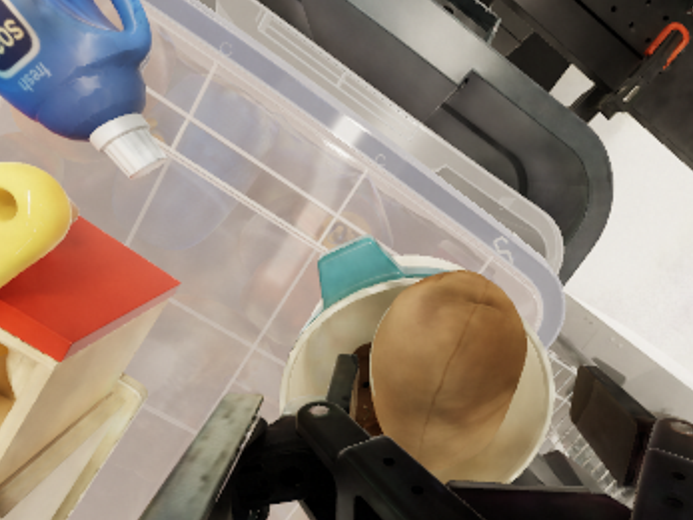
> Say which is nearer to the lens: the light brown oval toy near (x=452, y=347) or the surface at (x=152, y=281).
Closer: the light brown oval toy near (x=452, y=347)
> Say which is nearer to the lens: the surface at (x=514, y=103) or the surface at (x=0, y=297).
Closer: the surface at (x=0, y=297)
> Say which is nearer to the lens: the surface at (x=40, y=189) or the surface at (x=14, y=45).
Closer: the surface at (x=40, y=189)
> Say which is nearer to the lens: the surface at (x=454, y=307) or the surface at (x=80, y=421).
Closer: the surface at (x=454, y=307)
